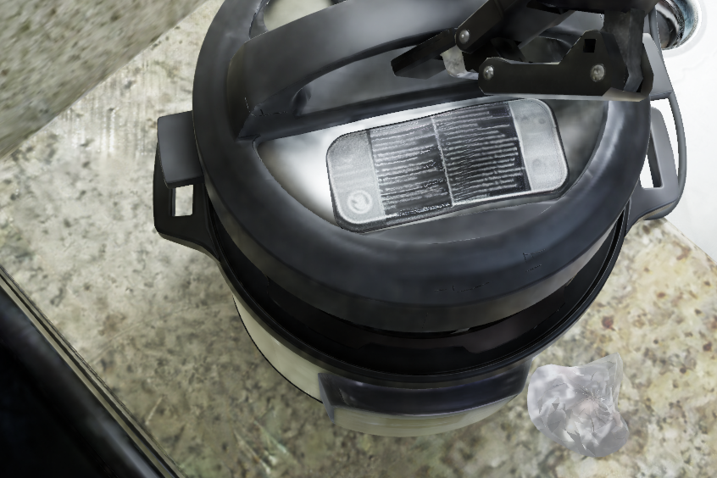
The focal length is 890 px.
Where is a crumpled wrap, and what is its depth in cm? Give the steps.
Location: (578, 423)
Opposite edges: (528, 412), (617, 403)
Apparent size = sqrt((617 - 528)**2 + (412 - 403)**2) = 89 px
Actual size ~ 6.3 cm
Distance from the camera = focal length * actual size / apparent size = 890 * 6.3 / 89 = 63.0 cm
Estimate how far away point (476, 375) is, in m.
0.449
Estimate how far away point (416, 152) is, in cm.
39.8
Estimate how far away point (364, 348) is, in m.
0.456
